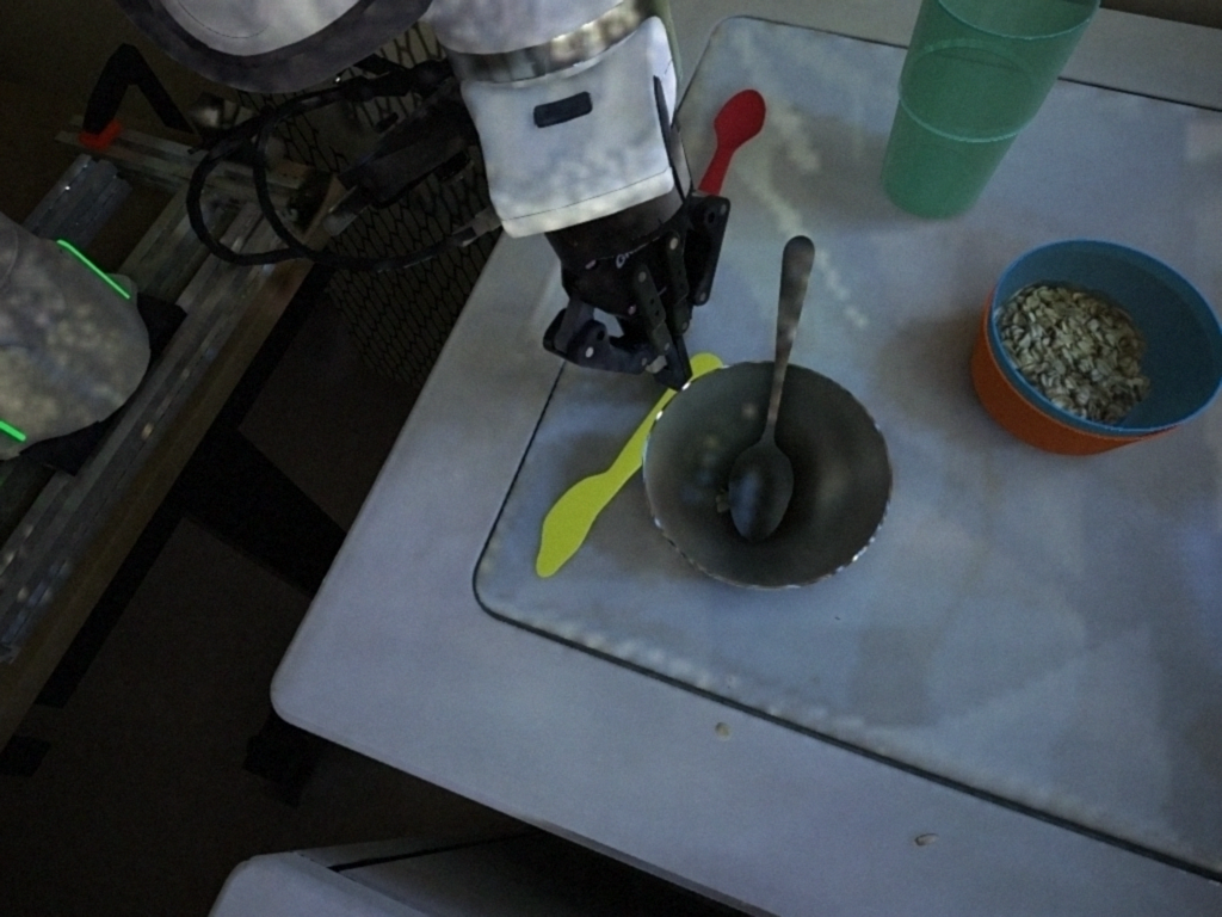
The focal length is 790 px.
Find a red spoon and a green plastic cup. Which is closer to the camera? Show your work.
Red spoon: at (738, 124), depth: about 56.8 cm
Green plastic cup: at (939, 124), depth: about 45.0 cm
Comparison: 45.0 < 56.8
Closer to the camera: green plastic cup
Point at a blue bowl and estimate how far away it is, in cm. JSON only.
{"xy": [1190, 374], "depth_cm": 42.5}
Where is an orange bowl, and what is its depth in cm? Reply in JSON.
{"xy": [1063, 437], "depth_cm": 41.5}
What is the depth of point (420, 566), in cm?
44.9
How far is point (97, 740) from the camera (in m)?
1.300
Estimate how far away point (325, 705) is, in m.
0.420
